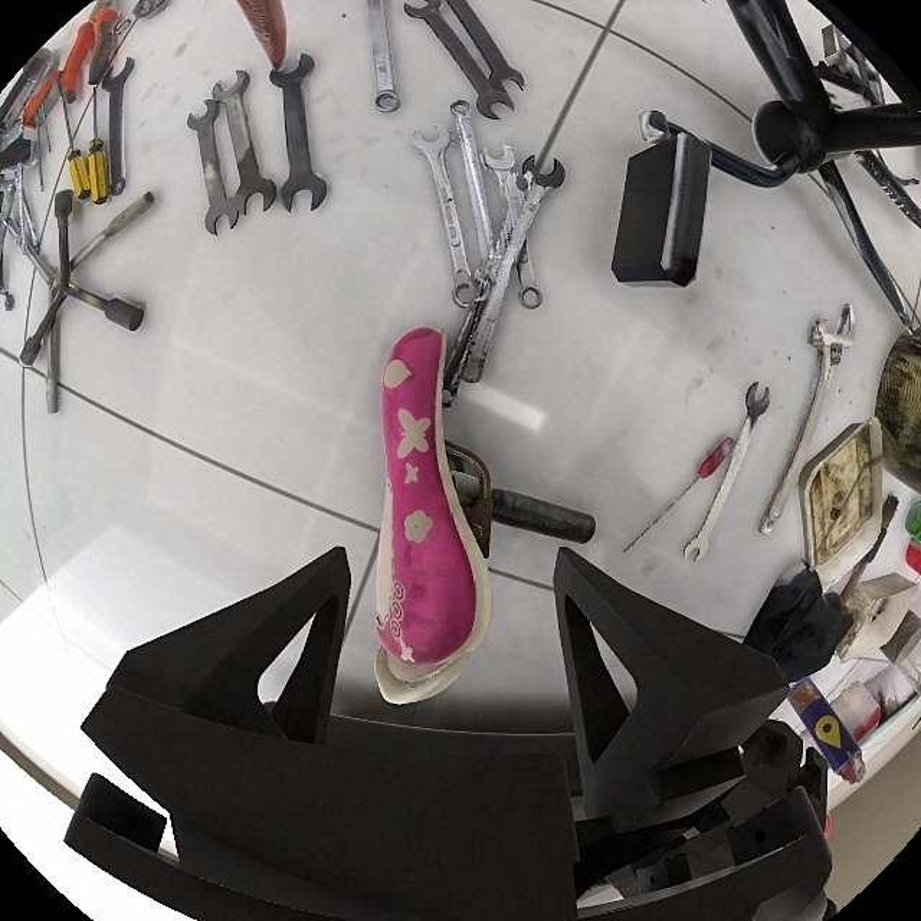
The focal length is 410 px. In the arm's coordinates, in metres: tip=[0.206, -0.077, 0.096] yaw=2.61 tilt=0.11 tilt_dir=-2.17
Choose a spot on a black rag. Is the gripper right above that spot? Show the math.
Black rag: pixel (797, 620)
Spot straight below the gripper: (453, 451)
Offset right in the picture ≈ 0.359 m
Offset up in the picture ≈ -0.189 m
Picture right, in the arm's axes = (cos(yaw), sin(yaw)) = (cos(2.61), sin(2.61)) = (-0.862, 0.507)
Picture up, in the arm's axes = (-sin(yaw), cos(yaw)) = (-0.507, -0.862)
Move = offset right · picture right + offset up · picture up = 0.359 · (-0.862, 0.507) + (-0.189) · (-0.507, -0.862) = (-0.214, 0.345) m
Target = tip + move = (0.206, -0.077) + (-0.214, 0.345) = (-0.008, 0.268) m
Distance to move = √((-0.214)² + 0.345²) = 0.406 m
Lined up (within 0.02 m)? 0.406 ≥ 0.02, so no
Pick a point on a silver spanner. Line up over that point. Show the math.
Silver spanner: pixel (387, 75)
Spot straight below the gripper: (453, 451)
Offset right in the picture ≈ -0.044 m
Offset up in the picture ≈ 0.242 m
Picture right, in the arm's axes = (cos(yaw), sin(yaw)) = (cos(2.61), sin(2.61)) = (-0.862, 0.507)
Picture up, in the arm's axes = (-sin(yaw), cos(yaw)) = (-0.507, -0.862)
Move = offset right · picture right + offset up · picture up = -0.044 · (-0.862, 0.507) + 0.242 · (-0.507, -0.862) = (-0.085, -0.231) m
Target = tip + move = (0.206, -0.077) + (-0.085, -0.231) = (0.121, -0.308) m
Distance to move = √((-0.085)² + (-0.231)²) = 0.246 m
Lined up before the move (within 0.02 m)? 0.246 ≥ 0.02, so no
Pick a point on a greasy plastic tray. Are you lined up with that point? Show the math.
Greasy plastic tray: pixel (854, 464)
Spot straight below the gripper: (453, 451)
Offset right in the picture ≈ 0.396 m
Offset up in the picture ≈ -0.023 m
Picture right, in the arm's axes = (cos(yaw), sin(yaw)) = (cos(2.61), sin(2.61)) = (-0.862, 0.507)
Picture up, in the arm's axes = (-sin(yaw), cos(yaw)) = (-0.507, -0.862)
Move = offset right · picture right + offset up · picture up = 0.396 · (-0.862, 0.507) + (-0.023) · (-0.507, -0.862) = (-0.330, 0.221) m
Target = tip + move = (0.206, -0.077) + (-0.330, 0.221) = (-0.124, 0.144) m
Distance to move = √((-0.330)² + 0.221²) = 0.397 m
Lined up (within 0.02 m)? 0.397 ≥ 0.02, so no
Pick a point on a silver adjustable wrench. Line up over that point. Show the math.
Silver adjustable wrench: pixel (829, 363)
Spot straight below the gripper: (453, 451)
Offset right in the picture ≈ 0.310 m
Offset up in the picture ≈ 0.069 m
Picture right, in the arm's axes = (cos(yaw), sin(yaw)) = (cos(2.61), sin(2.61)) = (-0.862, 0.507)
Picture up, in the arm's axes = (-sin(yaw), cos(yaw)) = (-0.507, -0.862)
Move = offset right · picture right + offset up · picture up = 0.310 · (-0.862, 0.507) + 0.069 · (-0.507, -0.862) = (-0.302, 0.098) m
Target = tip + move = (0.206, -0.077) + (-0.302, 0.098) = (-0.096, 0.021) m
Distance to move = √((-0.302)² + 0.098²) = 0.318 m
Lined up before the move (within 0.02 m)? 0.318 ≥ 0.02, so no
